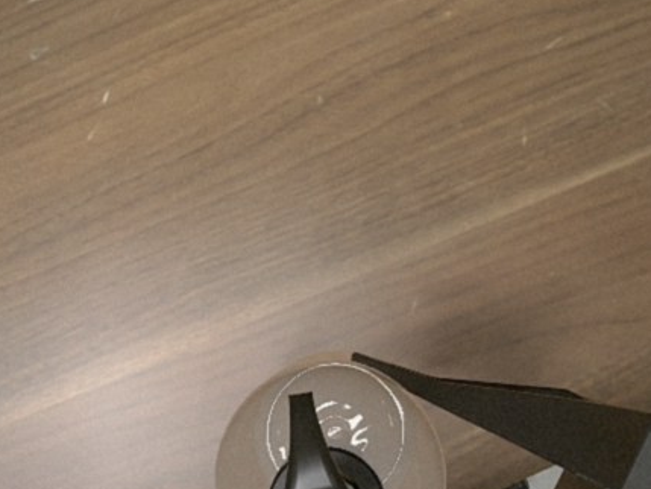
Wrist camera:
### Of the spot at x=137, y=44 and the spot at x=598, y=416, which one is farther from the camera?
The spot at x=137, y=44

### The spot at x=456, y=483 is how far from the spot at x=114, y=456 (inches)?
About 5.8 inches

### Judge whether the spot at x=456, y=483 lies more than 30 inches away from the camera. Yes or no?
No

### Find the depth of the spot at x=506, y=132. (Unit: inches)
About 16.8 inches

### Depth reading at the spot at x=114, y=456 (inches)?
About 16.3 inches

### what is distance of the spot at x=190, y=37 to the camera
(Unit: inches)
About 16.7 inches

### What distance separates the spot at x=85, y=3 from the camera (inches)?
About 16.6 inches

